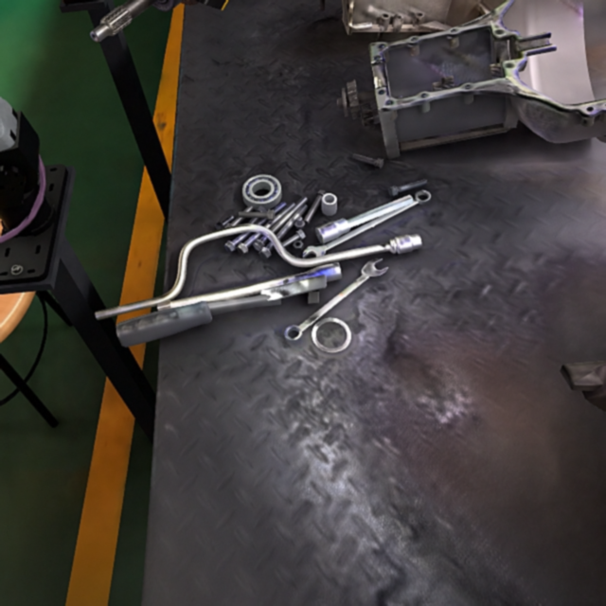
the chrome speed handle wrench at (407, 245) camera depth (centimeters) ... 82.4
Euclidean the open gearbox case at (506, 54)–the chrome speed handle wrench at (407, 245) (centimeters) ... 28.8
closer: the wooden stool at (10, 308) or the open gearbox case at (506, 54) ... open gearbox case
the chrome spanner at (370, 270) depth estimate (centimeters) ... 82.1
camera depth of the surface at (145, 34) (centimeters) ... 236.5
